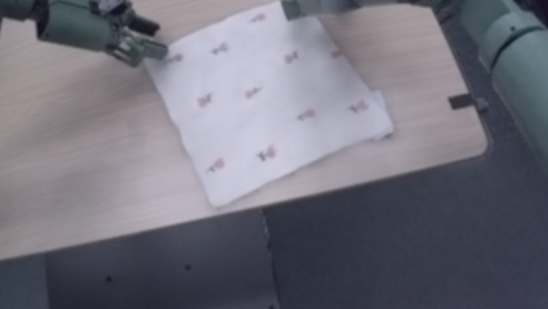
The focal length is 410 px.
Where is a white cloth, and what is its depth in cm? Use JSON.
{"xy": [261, 85], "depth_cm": 58.9}
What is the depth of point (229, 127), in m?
0.57
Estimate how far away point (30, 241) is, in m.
0.52
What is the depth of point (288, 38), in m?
0.61
